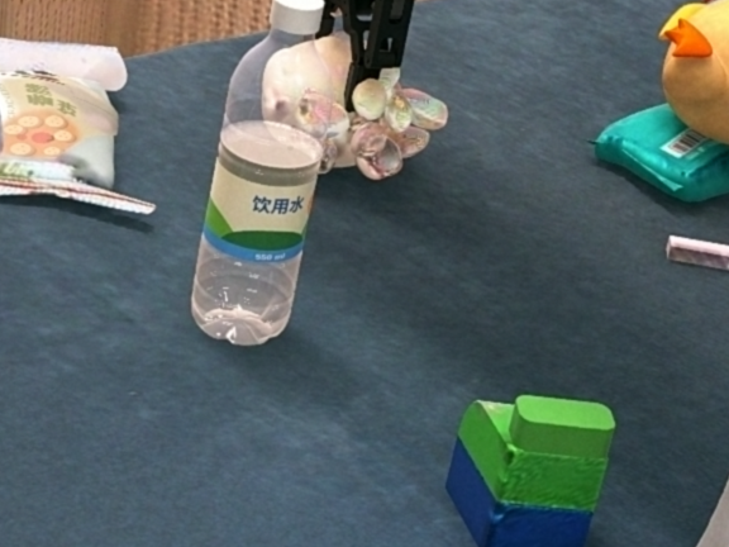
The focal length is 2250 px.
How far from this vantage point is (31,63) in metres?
1.656

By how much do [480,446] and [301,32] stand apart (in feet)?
0.876

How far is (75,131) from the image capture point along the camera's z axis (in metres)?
1.571

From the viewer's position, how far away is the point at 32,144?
155.4 centimetres

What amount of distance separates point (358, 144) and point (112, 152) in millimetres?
174

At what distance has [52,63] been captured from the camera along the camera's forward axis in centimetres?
166.5

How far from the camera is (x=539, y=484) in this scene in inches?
48.93

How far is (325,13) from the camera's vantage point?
1674 millimetres

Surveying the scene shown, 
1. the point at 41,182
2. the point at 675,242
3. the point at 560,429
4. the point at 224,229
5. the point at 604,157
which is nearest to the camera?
the point at 560,429

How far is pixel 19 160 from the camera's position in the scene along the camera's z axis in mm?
1545

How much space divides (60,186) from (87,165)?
2.7cm

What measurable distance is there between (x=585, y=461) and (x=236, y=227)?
274 millimetres

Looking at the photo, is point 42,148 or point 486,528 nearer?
point 486,528

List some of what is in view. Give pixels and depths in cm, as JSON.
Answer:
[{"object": "clear water bottle", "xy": [247, 194], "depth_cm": 136.0}, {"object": "white printed snack bag", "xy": [37, 117], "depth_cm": 157.0}]

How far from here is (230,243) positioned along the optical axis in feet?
4.520

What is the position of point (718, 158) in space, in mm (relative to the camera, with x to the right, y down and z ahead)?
(271, -88, 1723)

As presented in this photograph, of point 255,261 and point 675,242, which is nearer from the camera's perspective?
point 255,261

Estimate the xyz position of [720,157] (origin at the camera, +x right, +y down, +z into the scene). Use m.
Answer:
(0.274, -0.089, 1.726)
